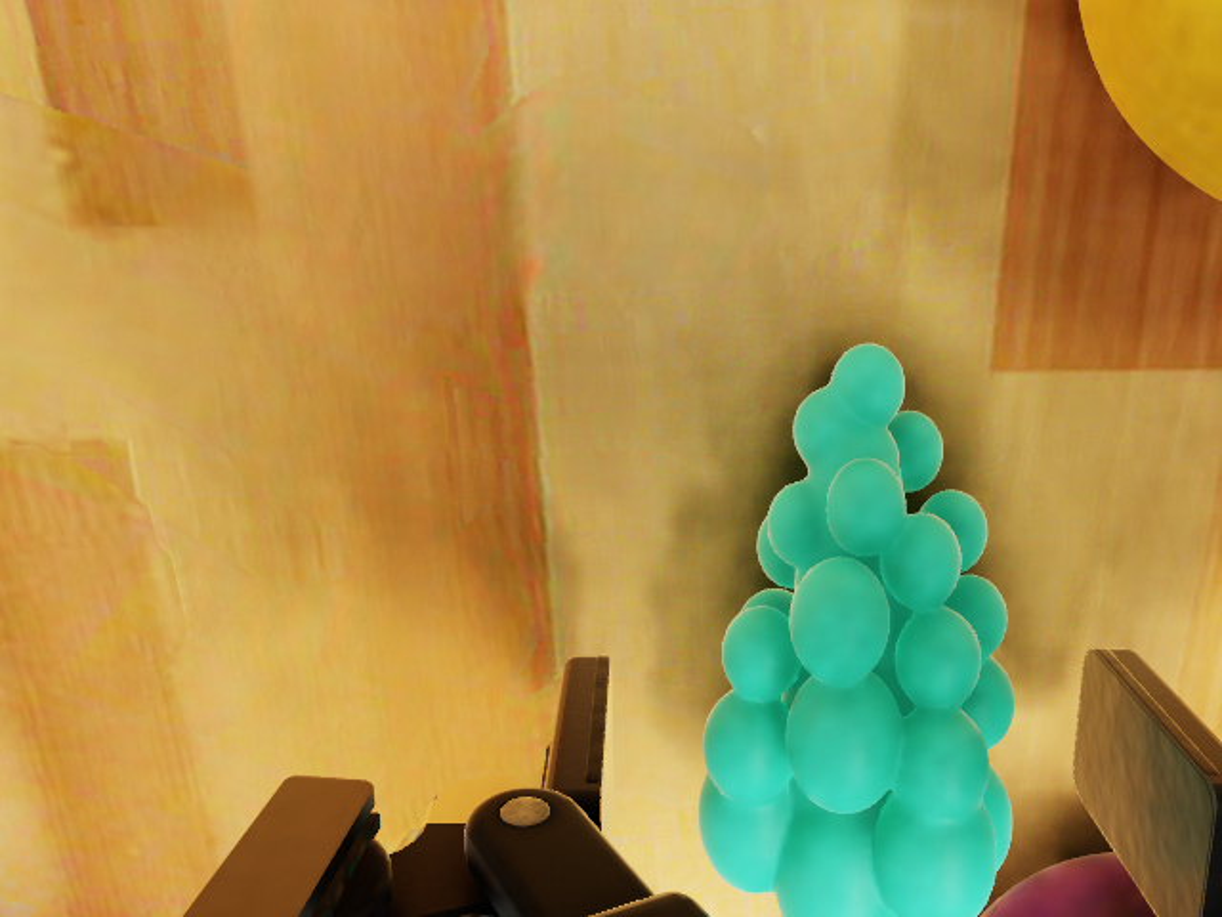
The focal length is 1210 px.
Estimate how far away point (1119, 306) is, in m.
0.152
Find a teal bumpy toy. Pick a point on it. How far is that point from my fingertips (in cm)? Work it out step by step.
Where the fingertips would meet: pixel (848, 694), depth: about 17.0 cm
Teal bumpy toy: pixel (850, 761), depth: about 14.1 cm
Ahead = object depth - fingertip depth = 14.1 - 17.0 = -2.9 cm
Right of the fingertips: about -0.5 cm
Down from the fingertips: about 0.2 cm
Total distance = sqrt(ahead^2 + right^2 + down^2) = sqrt((-2.9)^2 + (-0.5)^2 + 0.2^2) = 2.9 cm
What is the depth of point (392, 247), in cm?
15.7
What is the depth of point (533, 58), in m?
0.146
